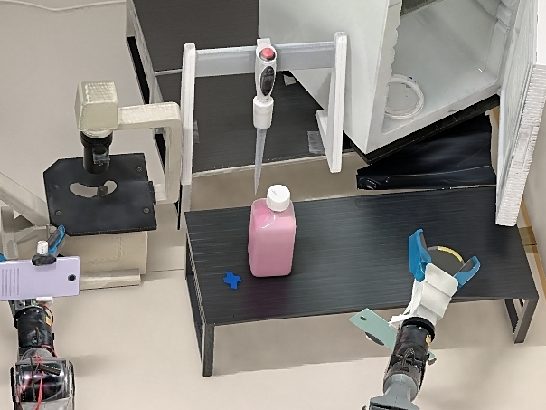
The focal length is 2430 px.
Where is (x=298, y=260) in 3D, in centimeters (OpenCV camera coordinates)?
(4.6, 9.8, 432.5)

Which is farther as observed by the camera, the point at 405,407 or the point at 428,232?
the point at 428,232

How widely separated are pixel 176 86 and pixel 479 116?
0.571 metres

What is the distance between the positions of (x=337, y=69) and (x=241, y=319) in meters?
0.477

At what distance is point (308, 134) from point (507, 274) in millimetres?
468

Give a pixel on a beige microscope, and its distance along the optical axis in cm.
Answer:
[102, 236], 437.8 cm

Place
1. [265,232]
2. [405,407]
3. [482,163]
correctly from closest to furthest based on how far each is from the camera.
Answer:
[405,407], [265,232], [482,163]

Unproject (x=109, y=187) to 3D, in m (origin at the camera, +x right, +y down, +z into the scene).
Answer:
(-0.298, -0.031, 4.451)

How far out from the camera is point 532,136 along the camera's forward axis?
13.620 ft

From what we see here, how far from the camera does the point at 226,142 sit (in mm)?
4488

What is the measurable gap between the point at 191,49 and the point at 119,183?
0.301 m

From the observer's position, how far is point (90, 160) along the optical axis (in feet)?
13.988

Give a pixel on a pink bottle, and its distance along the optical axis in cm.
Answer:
(272,225), 418.8 cm

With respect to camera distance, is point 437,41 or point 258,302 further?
point 437,41

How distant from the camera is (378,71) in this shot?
426.4 cm

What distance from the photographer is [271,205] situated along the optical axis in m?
4.168

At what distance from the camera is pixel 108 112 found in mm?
4163

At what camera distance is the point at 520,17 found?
4.345 metres

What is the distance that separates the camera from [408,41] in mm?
4581
